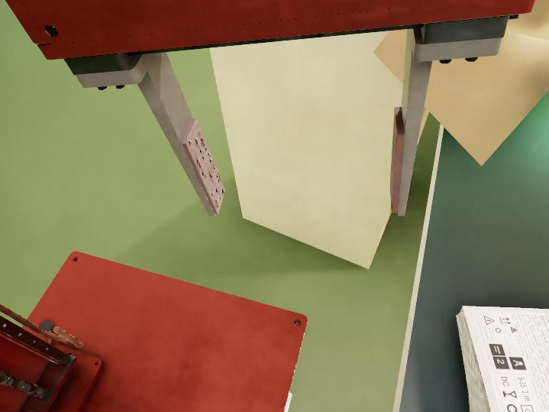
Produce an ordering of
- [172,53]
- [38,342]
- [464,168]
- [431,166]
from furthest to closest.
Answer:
[172,53]
[431,166]
[38,342]
[464,168]

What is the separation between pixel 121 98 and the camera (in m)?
1.630

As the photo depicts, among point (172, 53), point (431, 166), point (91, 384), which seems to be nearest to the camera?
point (91, 384)

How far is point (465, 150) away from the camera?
40.5 centimetres

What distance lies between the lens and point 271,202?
1.123m

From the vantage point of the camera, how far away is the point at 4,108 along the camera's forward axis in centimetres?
162.5

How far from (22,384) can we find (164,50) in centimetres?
70.5

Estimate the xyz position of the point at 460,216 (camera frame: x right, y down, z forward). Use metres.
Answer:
(0.167, 0.010, 0.362)

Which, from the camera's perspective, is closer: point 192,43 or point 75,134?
point 192,43

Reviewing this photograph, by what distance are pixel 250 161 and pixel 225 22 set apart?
0.891m

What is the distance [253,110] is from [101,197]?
742mm

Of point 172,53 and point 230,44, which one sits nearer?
point 230,44

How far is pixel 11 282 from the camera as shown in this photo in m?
1.187

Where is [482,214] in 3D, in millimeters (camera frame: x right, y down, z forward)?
(188, 8, 362)

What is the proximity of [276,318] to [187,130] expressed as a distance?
69.0 centimetres

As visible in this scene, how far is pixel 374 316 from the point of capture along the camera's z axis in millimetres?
1082

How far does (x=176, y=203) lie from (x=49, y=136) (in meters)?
0.617

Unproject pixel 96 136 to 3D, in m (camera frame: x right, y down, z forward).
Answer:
(-0.664, -0.260, 1.512)

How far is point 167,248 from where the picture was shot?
122.8 centimetres

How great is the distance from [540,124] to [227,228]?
954mm

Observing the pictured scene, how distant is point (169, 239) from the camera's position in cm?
124.6

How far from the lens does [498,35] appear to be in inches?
4.81

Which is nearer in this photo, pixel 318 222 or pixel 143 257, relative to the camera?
pixel 318 222
